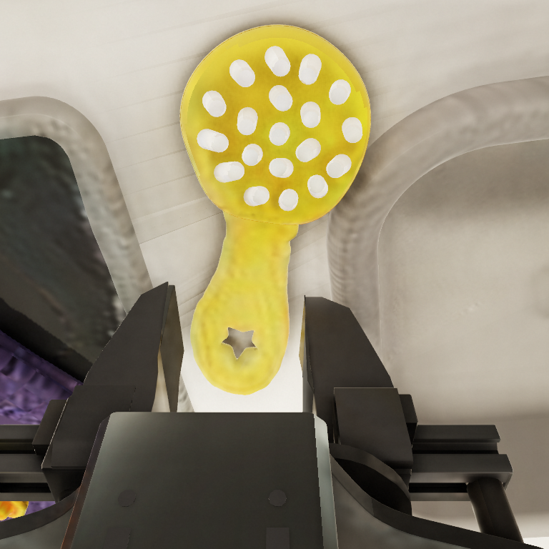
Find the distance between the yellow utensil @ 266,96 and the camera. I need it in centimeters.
approx. 11cm
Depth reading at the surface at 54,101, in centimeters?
approx. 12cm
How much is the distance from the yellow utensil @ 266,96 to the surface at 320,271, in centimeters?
approx. 5cm
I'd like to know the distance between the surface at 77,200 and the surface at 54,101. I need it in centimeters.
approx. 2cm
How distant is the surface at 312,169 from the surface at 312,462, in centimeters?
approx. 7cm
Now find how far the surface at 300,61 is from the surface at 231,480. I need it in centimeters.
approx. 8cm
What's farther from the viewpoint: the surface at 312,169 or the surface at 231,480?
the surface at 312,169
